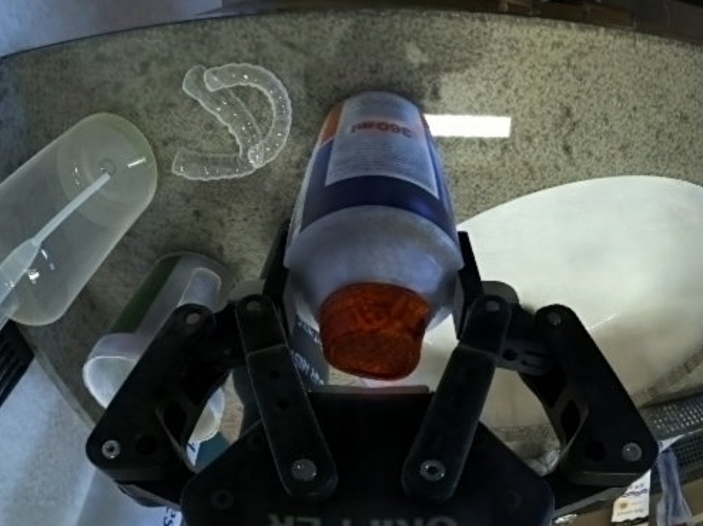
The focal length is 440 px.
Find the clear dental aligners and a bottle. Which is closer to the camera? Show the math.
Clear dental aligners: pixel (207, 164), depth ~ 24.9 cm
Bottle: pixel (378, 214), depth ~ 13.2 cm
Comparison: 13.2 < 24.9
Closer to the camera: bottle
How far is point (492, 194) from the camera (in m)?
0.27
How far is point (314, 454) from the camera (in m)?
0.08
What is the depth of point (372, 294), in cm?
12.2
